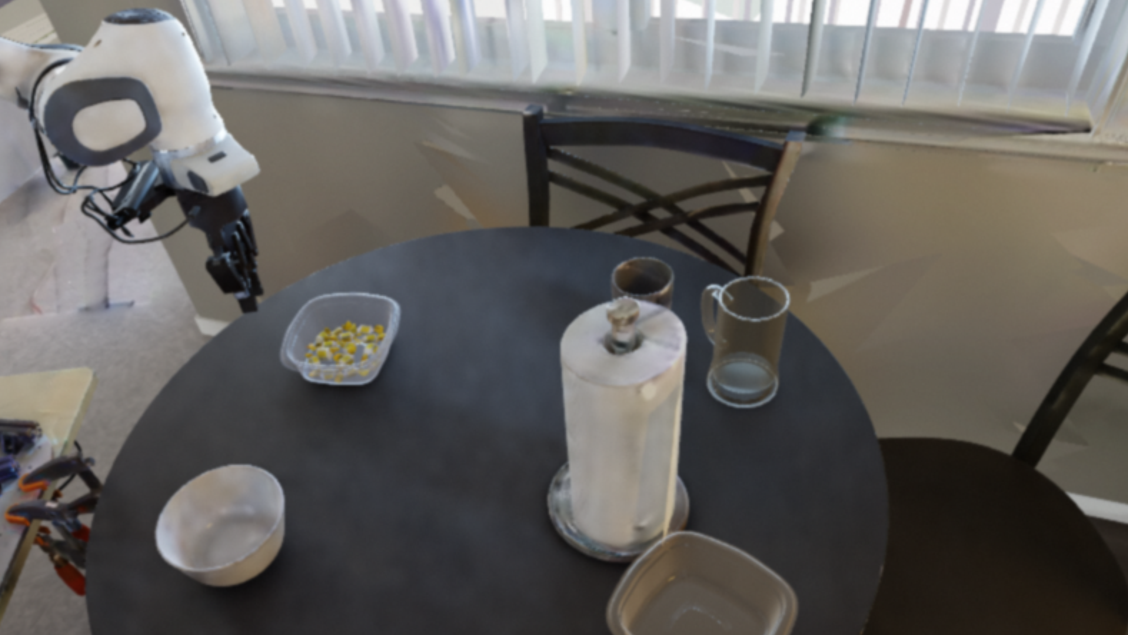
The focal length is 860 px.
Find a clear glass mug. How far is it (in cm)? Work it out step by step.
Location: (745, 336)
Edge pixels: (745, 277), (745, 407)
Size in pixels = 407 - 277 = 130 px
True size ≈ 17.4 cm
Distance = focal length × true size / size in pixels = 860 × 17.4 / 130 = 115.1 cm
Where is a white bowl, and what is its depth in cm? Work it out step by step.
Location: (248, 534)
Edge pixels: (157, 525), (284, 525)
Size in pixels = 284 - 157 = 127 px
True size ≈ 16.0 cm
Distance = focal length × true size / size in pixels = 860 × 16.0 / 127 = 108.3 cm
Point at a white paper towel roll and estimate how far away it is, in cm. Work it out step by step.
Location: (631, 425)
Edge pixels: (566, 423), (680, 423)
Size in pixels = 680 - 566 = 114 px
True size ≈ 11.9 cm
Distance = focal length × true size / size in pixels = 860 × 11.9 / 114 = 89.8 cm
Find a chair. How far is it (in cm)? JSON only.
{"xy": [948, 608], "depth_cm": 124.2}
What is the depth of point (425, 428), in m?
1.221
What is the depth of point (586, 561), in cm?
103.8
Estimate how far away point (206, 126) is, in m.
0.942
